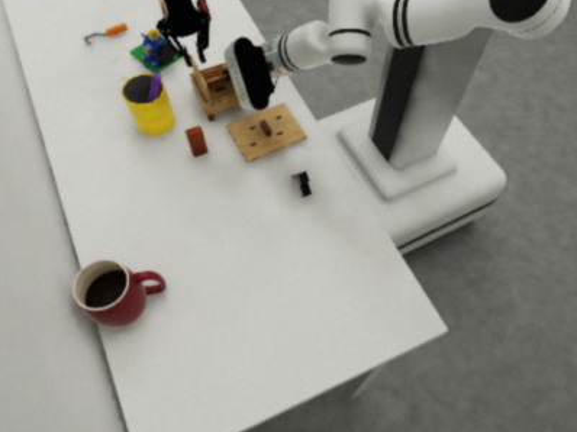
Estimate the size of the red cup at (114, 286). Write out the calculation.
Real size ≈ 10.5 cm
Opposite edges: (89, 263), (143, 312)
Size in pixels = √((143 - 89)² + (312 - 263)²) = 73 px
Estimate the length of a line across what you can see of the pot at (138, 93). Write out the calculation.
Real size ≈ 7.3 cm
Opposite edges: (130, 111), (169, 97)
Size in pixels = √((169 - 130)² + (111 - 97)²) = 41 px
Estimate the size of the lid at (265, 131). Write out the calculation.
Real size ≈ 12.6 cm
Opposite edges: (236, 144), (295, 119)
Size in pixels = √((295 - 236)² + (144 - 119)²) = 64 px
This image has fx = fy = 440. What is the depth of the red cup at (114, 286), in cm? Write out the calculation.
Depth = focal length · real size / size in pixels = 440 · 10.5 / 73 = 63.3 cm
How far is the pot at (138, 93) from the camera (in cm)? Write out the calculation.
Depth = focal length · real size / size in pixels = 440 · 7.3 / 41 = 78.3 cm
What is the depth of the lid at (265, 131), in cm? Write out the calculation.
Depth = focal length · real size / size in pixels = 440 · 12.6 / 64 = 86.6 cm
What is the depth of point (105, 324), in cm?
64.0
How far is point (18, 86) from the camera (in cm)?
84.7
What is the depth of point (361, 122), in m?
1.38
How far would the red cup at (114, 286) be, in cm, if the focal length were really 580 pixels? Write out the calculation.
Depth = focal length · real size / size in pixels = 580 · 10.5 / 73 = 83.4 cm
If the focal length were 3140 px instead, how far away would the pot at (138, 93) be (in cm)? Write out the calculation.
Depth = focal length · real size / size in pixels = 3140 · 7.3 / 41 = 559.1 cm
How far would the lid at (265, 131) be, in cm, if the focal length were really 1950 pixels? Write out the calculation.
Depth = focal length · real size / size in pixels = 1950 · 12.6 / 64 = 383.9 cm
